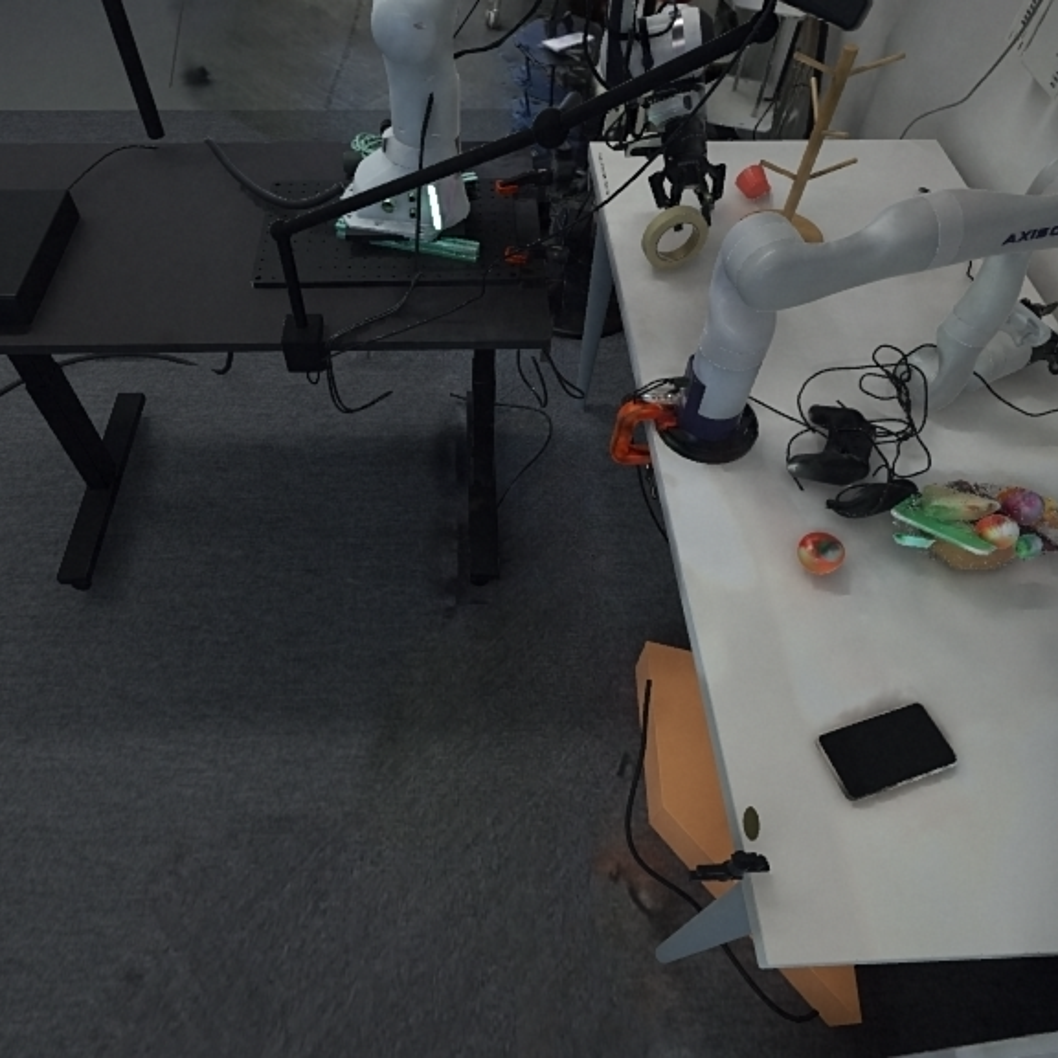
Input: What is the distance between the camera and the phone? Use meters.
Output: About 0.939 m.
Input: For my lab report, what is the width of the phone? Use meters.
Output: About 0.084 m.
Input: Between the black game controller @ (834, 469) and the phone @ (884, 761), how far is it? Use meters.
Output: About 0.419 m.
